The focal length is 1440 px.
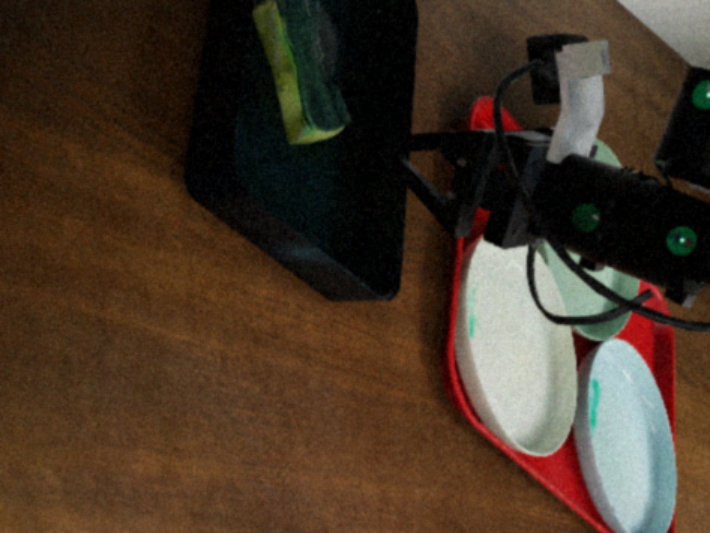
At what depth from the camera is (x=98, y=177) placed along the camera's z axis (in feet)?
2.616

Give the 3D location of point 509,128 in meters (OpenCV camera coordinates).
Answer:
(0.132, -0.118, 1.233)

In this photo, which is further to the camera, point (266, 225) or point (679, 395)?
point (679, 395)

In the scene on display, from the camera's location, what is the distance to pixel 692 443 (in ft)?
4.851

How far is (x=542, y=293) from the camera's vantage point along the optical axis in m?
1.218

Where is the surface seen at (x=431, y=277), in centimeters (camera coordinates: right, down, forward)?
(5.8, 0.8, 109.3)

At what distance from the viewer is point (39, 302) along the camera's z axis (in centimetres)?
73.8

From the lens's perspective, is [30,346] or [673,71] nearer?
[30,346]

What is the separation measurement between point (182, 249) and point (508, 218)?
194 mm

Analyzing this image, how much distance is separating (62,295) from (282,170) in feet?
0.743

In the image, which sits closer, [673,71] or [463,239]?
[463,239]

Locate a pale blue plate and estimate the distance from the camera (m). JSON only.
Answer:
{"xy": [632, 505], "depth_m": 1.300}

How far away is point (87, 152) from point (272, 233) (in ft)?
0.443

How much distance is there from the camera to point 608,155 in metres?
1.328

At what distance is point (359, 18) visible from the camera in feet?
3.501

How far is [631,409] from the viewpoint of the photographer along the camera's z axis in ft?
4.414

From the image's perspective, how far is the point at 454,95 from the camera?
1.193 m

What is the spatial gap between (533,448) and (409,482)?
17.7 cm
